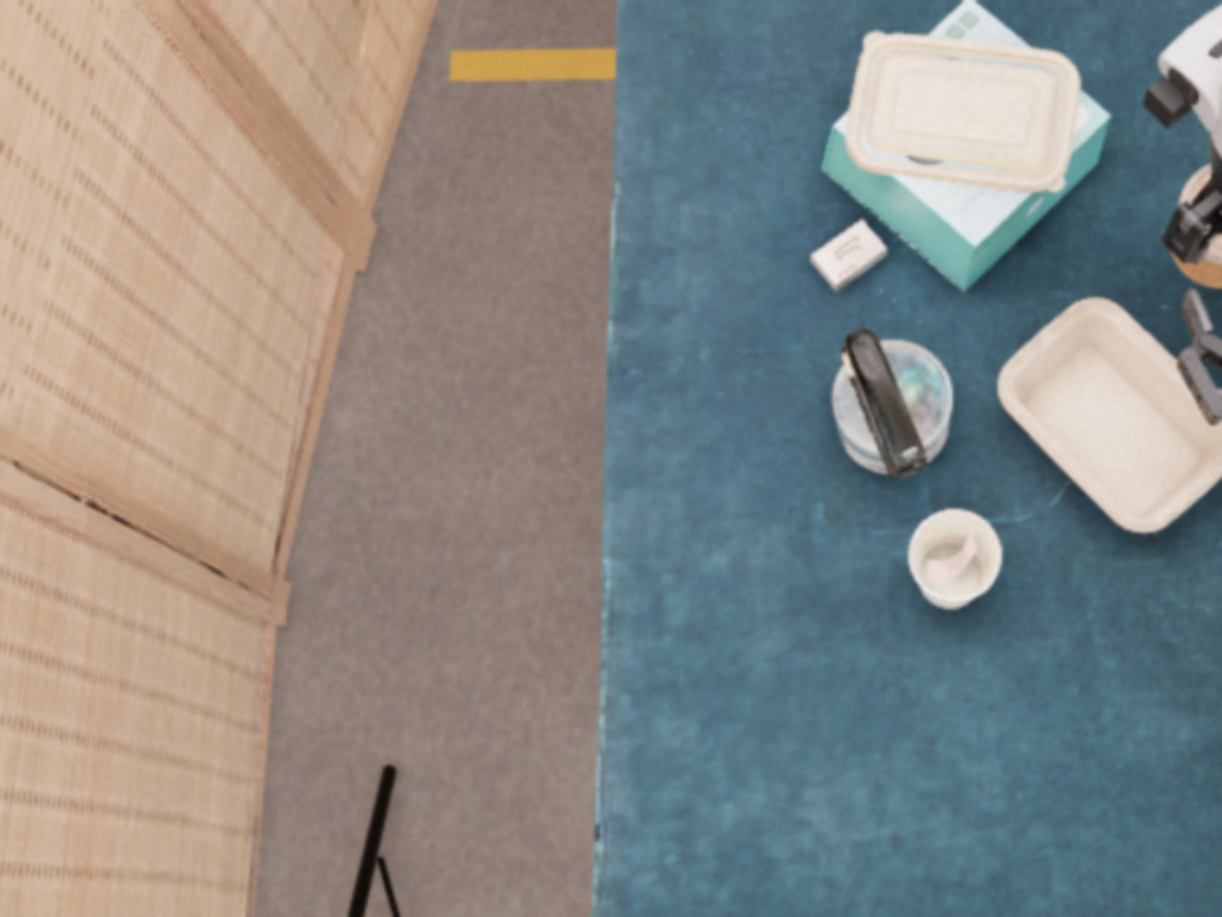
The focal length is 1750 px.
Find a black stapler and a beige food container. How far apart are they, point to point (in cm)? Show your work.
Black stapler: at (911, 454), depth: about 137.7 cm
Beige food container: at (1064, 383), depth: about 149.4 cm
Difference across the image: about 15.5 cm
Depth difference = 149.4 - 137.7 = 11.7 cm
Straight-line distance = sqrt(difference across the image^2 + depth difference^2) = sqrt(15.5^2 + 11.7^2) = 19.4 cm
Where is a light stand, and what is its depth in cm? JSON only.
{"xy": [362, 873], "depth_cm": 195.7}
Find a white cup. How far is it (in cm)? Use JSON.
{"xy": [936, 541], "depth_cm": 144.7}
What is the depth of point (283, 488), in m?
2.21
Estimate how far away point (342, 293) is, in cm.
230.0
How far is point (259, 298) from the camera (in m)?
2.06
